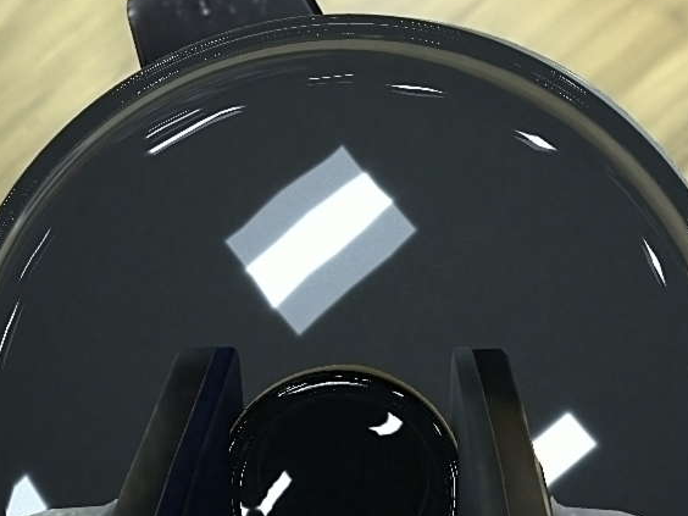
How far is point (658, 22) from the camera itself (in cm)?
19.1

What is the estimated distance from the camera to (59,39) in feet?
0.649

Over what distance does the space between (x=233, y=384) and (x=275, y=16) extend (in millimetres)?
68

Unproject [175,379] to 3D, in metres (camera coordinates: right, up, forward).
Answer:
(-0.019, -0.014, 0.098)

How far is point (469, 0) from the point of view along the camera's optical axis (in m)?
0.192

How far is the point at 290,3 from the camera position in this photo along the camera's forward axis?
0.141 meters

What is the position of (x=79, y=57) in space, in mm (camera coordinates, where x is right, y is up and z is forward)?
(-60, 46, 198)

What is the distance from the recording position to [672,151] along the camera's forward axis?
192mm

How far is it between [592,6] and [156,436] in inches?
5.84

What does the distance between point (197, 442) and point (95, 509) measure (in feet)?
0.036

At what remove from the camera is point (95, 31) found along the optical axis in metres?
0.197

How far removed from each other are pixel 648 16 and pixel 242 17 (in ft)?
0.329

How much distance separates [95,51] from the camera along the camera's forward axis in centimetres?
19.8

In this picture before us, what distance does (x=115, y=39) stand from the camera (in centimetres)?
19.7

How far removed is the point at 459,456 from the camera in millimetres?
97

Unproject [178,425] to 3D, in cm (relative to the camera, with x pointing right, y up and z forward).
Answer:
(-1.7, -1.8, 9.0)

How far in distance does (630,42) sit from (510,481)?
0.460 feet
